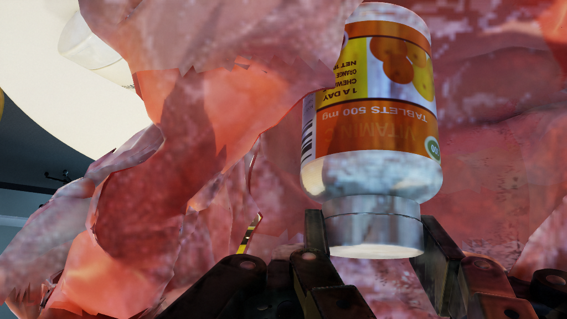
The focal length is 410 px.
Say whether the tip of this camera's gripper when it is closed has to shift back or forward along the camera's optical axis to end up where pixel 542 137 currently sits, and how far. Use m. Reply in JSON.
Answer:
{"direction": "forward", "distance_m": 0.071}

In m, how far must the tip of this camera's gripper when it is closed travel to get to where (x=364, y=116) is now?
0.051

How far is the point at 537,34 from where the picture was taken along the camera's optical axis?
0.729 ft

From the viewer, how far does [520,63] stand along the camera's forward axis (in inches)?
9.68

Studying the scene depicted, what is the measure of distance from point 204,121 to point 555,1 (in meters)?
0.222

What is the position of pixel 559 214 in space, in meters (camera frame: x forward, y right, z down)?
(0.123, 0.082, 0.016)

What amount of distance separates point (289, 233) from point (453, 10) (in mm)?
137

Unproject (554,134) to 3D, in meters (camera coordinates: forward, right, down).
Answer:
(0.231, 0.151, -0.014)

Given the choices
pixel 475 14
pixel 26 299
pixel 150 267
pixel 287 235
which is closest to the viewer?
pixel 150 267

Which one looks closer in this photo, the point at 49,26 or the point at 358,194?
the point at 358,194

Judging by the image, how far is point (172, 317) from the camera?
3.66 inches

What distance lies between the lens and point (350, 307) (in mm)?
92

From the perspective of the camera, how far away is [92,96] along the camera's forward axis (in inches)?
13.01

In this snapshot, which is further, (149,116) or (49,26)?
(49,26)

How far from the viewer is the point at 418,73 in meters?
0.158

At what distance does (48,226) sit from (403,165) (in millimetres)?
106

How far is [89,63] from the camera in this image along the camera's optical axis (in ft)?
0.735

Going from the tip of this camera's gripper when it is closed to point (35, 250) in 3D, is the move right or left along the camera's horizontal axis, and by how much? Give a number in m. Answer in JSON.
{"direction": "left", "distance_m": 0.084}

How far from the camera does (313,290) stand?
99 mm

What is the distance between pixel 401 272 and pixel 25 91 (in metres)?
0.308

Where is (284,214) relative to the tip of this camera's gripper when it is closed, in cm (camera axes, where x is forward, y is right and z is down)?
(1.3, -3.3, -0.6)

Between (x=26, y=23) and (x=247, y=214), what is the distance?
0.182m

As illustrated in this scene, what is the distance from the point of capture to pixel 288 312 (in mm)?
118

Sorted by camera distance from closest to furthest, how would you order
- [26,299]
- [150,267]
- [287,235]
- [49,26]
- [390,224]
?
1. [150,267]
2. [26,299]
3. [390,224]
4. [287,235]
5. [49,26]

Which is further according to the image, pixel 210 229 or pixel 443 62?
pixel 443 62

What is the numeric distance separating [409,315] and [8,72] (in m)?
0.306

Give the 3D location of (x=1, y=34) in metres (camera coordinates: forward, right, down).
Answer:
(0.250, -0.170, -0.076)
